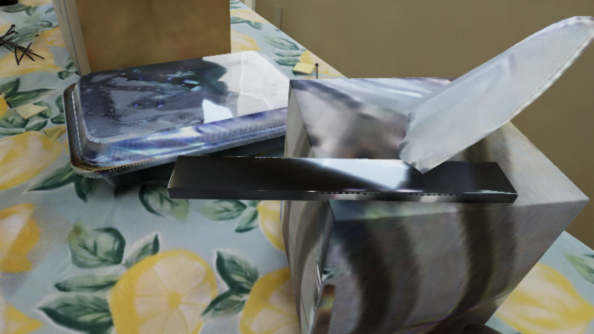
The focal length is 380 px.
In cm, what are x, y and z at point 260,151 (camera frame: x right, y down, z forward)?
(-3.6, -1.5, 36.8)

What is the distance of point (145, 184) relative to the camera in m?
0.332

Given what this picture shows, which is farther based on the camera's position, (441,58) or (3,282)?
(441,58)

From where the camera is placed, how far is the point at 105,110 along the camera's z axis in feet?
1.029

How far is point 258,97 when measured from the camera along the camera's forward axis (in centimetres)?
35.5

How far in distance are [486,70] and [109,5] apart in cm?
36.6

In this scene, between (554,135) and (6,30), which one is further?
(554,135)

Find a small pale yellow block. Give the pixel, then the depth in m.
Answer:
(32, 109), 0.396 m

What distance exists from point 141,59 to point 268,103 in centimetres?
19.1

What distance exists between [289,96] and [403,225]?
0.113m

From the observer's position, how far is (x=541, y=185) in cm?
17.3

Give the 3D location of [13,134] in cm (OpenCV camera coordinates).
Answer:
(-27.6, -3.1, 36.7)

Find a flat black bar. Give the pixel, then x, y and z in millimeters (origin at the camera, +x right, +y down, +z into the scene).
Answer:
(408,183), at (47, 7, 159)

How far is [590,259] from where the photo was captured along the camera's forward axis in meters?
0.307

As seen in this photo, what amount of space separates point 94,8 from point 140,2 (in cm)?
5.7

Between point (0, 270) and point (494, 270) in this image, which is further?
point (0, 270)

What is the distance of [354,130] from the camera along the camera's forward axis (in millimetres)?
195

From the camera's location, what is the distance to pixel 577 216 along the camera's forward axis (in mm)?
866

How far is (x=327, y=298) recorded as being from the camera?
186 millimetres
